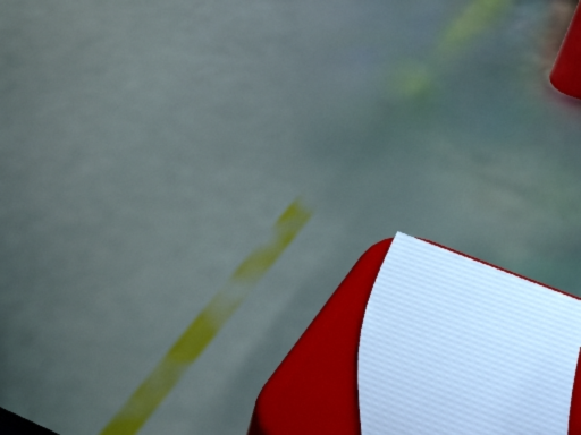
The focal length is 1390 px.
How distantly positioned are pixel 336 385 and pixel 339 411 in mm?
29

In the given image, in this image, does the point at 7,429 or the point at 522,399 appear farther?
the point at 522,399

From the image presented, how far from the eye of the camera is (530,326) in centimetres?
127.4

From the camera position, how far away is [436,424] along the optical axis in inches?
47.00

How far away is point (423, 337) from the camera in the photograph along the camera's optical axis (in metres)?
1.266

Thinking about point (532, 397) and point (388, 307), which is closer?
point (532, 397)

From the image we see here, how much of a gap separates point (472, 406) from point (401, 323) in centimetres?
11.2

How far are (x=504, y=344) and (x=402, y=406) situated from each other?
0.391 feet

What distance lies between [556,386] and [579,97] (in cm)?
109.8

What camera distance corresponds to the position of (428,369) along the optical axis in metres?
1.238

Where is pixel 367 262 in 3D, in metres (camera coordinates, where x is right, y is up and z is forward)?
(0.074, -0.043, 1.344)

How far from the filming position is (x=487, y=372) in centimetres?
123.5

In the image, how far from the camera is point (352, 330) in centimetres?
128.2

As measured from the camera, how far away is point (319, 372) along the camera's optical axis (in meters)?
1.246

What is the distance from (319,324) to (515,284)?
191 millimetres

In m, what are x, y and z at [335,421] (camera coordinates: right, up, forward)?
(0.039, -0.178, 1.205)

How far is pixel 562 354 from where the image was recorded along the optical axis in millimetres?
1250

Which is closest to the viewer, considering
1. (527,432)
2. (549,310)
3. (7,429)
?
(7,429)

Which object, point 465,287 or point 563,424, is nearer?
point 563,424

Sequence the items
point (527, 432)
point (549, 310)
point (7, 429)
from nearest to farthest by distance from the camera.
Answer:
1. point (7, 429)
2. point (527, 432)
3. point (549, 310)

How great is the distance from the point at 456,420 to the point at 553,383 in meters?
0.098

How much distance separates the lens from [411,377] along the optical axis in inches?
48.47

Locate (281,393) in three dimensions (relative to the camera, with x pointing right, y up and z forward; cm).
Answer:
(-0.8, -15.6, 122.8)
